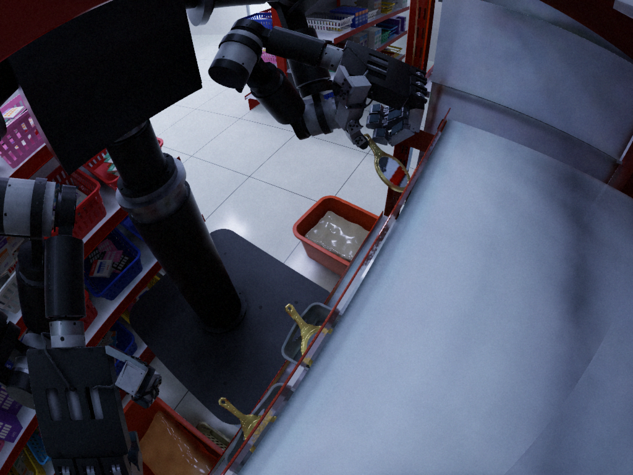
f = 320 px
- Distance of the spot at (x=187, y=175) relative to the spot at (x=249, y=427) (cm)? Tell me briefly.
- Estimated: 204.5cm.
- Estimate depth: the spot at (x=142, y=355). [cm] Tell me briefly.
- Around 121.0cm.
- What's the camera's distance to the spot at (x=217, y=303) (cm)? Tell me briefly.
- Maybe 90.5cm.
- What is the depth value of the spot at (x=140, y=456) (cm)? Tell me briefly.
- The camera is 31.8cm from the spot at (x=140, y=456).
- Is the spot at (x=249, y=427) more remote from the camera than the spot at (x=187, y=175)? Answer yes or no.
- No.
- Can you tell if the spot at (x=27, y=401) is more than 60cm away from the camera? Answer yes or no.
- No.
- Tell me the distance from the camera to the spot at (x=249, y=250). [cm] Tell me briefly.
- Maybe 122.9cm.
